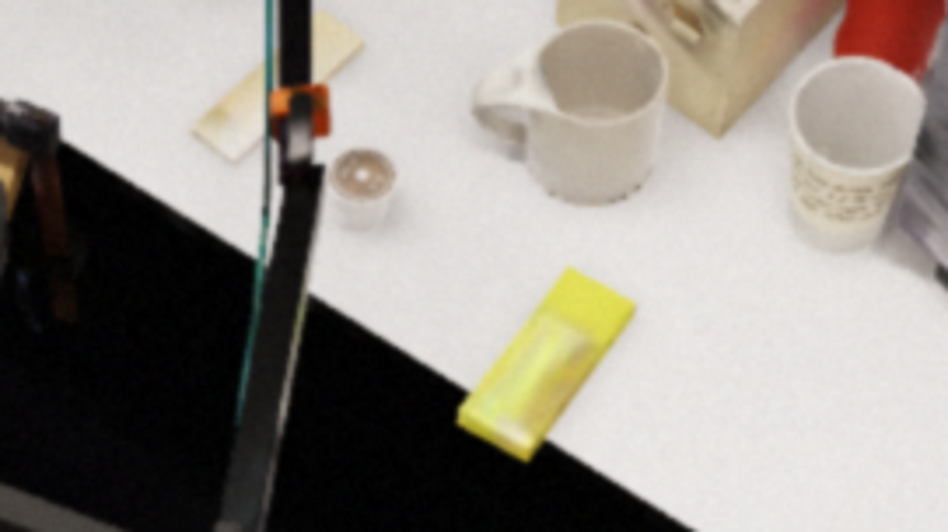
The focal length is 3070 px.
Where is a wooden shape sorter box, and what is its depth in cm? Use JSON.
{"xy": [694, 29], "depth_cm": 206.7}
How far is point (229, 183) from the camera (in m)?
1.968
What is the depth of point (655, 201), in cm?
200.0
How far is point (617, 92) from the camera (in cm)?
200.8
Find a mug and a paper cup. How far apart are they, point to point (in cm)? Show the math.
Mug: pixel (585, 134), depth ≈ 191.3 cm
Paper cup: pixel (865, 110), depth ≈ 196.6 cm
Difference in the image plane ≈ 17.6 cm
Depth difference = 196.6 − 191.3 = 5.3 cm
Total distance = √(difference in the image plane² + depth difference²) = √(17.6² + 5.3²) = 18.4 cm
